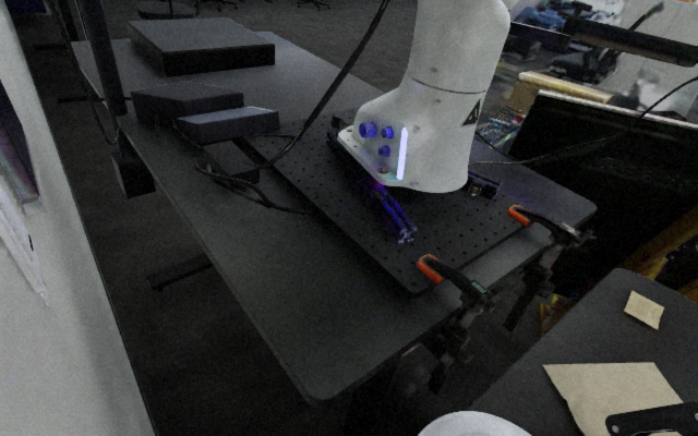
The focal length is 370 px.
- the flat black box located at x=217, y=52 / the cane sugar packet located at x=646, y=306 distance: 103.6 centimetres.
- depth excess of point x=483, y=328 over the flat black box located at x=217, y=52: 64.7 centimetres.
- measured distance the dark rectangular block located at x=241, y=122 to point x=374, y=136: 25.7 centimetres.
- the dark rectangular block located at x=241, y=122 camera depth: 65.5 centimetres.
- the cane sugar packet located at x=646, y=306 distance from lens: 57.3 centimetres.
